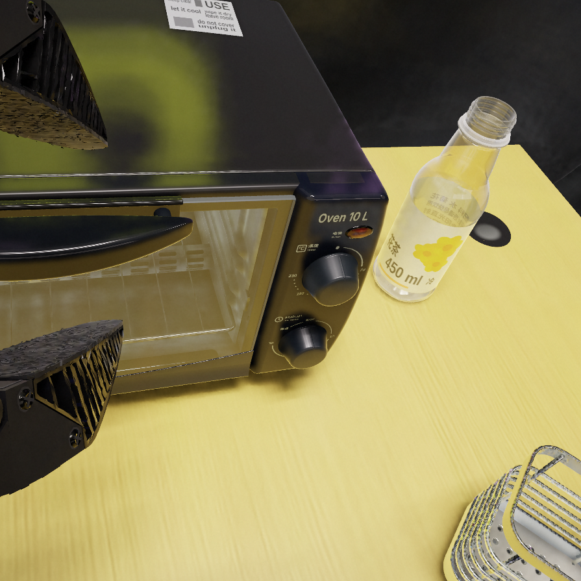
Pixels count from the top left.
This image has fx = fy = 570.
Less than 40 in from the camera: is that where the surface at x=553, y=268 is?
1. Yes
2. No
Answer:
1
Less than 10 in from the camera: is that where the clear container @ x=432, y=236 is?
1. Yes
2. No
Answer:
2
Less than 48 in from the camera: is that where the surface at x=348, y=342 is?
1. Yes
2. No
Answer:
1
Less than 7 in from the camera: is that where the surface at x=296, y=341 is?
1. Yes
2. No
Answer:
2
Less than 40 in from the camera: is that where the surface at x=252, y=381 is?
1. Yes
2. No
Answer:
1
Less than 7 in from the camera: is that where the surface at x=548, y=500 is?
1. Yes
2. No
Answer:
2
